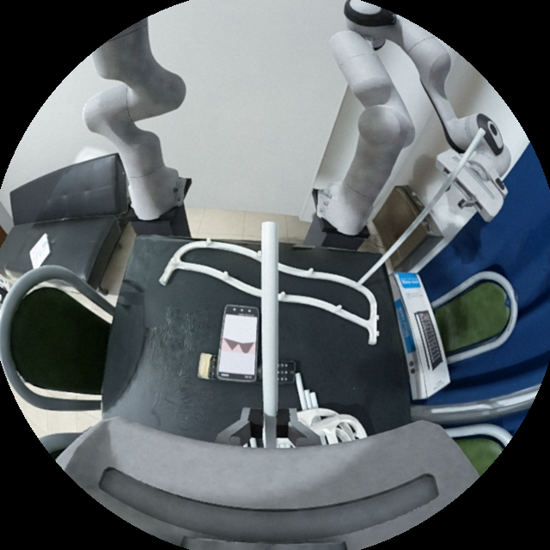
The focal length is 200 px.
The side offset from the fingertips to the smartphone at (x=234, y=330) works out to 7.6 cm left.
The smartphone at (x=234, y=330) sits 37.3 cm from the camera.
